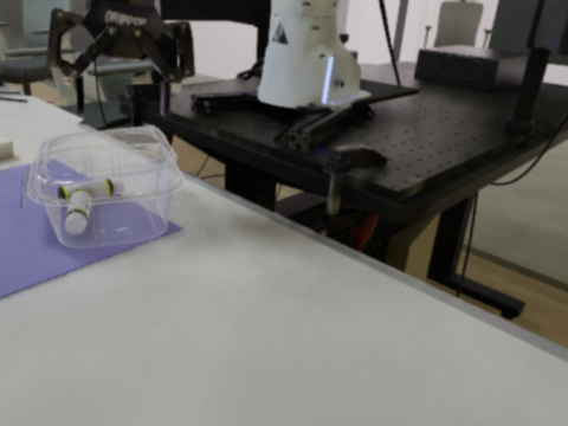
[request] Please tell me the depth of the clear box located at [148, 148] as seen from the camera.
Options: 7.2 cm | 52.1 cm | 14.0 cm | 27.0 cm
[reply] 52.1 cm
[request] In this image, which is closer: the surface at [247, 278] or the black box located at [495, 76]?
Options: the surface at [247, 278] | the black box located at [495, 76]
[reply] the surface at [247, 278]
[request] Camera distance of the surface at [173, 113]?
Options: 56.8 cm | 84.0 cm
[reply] 84.0 cm
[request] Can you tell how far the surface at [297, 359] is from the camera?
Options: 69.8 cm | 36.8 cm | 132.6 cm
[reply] 36.8 cm
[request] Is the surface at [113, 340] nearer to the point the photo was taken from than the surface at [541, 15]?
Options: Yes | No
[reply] Yes
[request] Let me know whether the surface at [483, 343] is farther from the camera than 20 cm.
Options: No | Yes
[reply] Yes
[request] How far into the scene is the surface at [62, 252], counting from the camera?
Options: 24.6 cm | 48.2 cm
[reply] 48.2 cm
